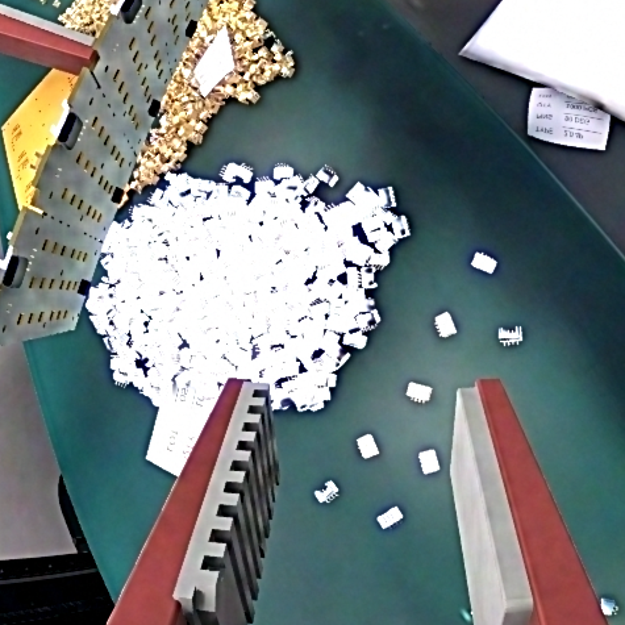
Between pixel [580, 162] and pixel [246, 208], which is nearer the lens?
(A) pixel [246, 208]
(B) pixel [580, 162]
(B) pixel [580, 162]
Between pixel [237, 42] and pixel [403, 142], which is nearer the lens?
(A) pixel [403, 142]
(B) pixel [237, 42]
(A) pixel [403, 142]
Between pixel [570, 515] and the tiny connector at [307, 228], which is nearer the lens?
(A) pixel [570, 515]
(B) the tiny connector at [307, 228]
(A) pixel [570, 515]
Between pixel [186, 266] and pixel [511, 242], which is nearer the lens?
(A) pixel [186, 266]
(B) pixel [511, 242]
(B) pixel [511, 242]
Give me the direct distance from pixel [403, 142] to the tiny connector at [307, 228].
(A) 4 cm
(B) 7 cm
(B) 7 cm
